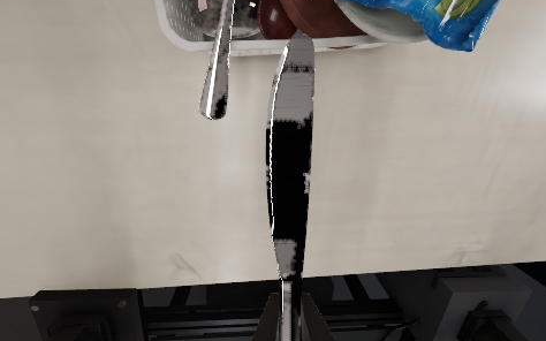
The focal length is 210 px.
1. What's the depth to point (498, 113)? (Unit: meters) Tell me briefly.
The distance from the camera to point (498, 113) is 0.27m.
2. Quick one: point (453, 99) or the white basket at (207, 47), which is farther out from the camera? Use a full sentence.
For the white basket at (207, 47) versus point (453, 99), the deeper object is point (453, 99).
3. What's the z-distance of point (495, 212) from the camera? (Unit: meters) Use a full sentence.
From where the picture was taken, point (495, 212) is about 0.33m away.
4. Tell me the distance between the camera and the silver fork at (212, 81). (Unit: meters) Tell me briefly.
The camera depth at the silver fork at (212, 81) is 0.14m.
